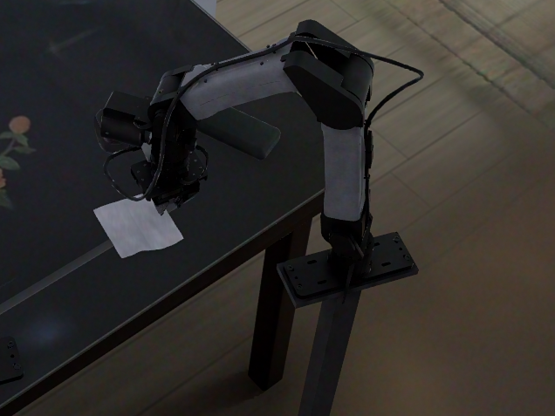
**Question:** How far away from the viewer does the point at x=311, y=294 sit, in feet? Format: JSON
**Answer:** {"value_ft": 5.7}

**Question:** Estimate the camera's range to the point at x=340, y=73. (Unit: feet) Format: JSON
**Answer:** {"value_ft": 4.8}

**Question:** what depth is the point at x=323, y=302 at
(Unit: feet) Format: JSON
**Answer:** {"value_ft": 6.1}

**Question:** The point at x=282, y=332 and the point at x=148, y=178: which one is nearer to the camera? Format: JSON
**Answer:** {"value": "point at x=148, y=178"}

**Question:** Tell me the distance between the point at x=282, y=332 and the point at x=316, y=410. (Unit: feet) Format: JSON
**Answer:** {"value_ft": 0.9}

